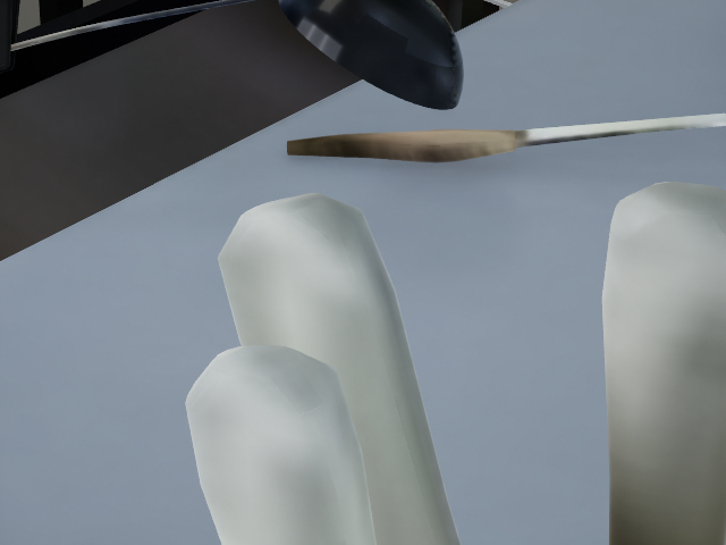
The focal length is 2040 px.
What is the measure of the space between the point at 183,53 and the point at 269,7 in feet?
0.292

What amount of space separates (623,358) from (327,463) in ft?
0.279

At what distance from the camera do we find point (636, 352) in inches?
15.92

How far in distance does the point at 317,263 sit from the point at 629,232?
0.060 meters

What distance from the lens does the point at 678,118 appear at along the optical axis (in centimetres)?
108.6

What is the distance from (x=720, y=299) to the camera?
39.2 centimetres

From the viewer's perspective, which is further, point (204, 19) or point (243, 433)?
point (204, 19)

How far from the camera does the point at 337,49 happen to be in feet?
3.180

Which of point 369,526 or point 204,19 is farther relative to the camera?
point 204,19

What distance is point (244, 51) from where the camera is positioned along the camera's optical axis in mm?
1489

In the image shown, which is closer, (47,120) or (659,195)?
(659,195)

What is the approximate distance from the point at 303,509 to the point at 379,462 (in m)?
0.053

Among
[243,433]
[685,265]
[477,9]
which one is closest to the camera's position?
[243,433]

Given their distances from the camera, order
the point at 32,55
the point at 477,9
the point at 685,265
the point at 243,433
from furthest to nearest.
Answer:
the point at 477,9
the point at 32,55
the point at 685,265
the point at 243,433

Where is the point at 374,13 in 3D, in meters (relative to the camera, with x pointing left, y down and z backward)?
(-0.006, -0.124, -0.975)

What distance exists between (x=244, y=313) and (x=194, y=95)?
108.1 cm

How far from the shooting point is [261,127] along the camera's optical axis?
1538mm

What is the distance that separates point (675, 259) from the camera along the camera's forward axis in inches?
15.34

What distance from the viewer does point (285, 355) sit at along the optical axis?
347 millimetres

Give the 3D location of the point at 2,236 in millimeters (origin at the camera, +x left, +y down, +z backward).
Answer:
(241, -24, -1366)

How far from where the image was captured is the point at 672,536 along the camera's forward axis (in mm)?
432

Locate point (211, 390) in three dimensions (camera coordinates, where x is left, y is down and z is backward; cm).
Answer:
(2.6, 2.0, -34.6)

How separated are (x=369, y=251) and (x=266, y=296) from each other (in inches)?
0.85
